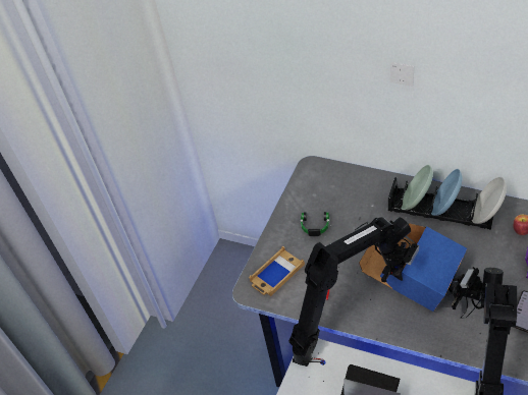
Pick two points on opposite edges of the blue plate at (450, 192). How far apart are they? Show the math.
True span ≈ 19.4 cm
Opposite edges: (433, 215), (460, 171)
Apparent span = √((460 − 433)² + (215 − 171)²) = 52 px
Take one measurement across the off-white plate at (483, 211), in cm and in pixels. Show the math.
True span ≈ 19.6 cm
Opposite edges: (475, 223), (503, 178)
Apparent span = √((503 − 475)² + (223 − 178)²) = 53 px
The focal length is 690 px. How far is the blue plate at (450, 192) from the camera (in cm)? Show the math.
Depth = focal length × true span / apparent span = 690 × 19.4 / 52 = 257.4 cm
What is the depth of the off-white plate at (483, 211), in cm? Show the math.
Depth = focal length × true span / apparent span = 690 × 19.6 / 53 = 255.2 cm
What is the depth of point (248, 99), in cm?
275.6
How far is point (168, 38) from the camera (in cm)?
264.5
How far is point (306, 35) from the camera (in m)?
2.422
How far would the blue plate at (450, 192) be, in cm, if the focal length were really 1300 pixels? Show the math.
Depth = focal length × true span / apparent span = 1300 × 19.4 / 52 = 485.0 cm
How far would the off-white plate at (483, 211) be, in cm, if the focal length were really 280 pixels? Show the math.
Depth = focal length × true span / apparent span = 280 × 19.6 / 53 = 103.5 cm
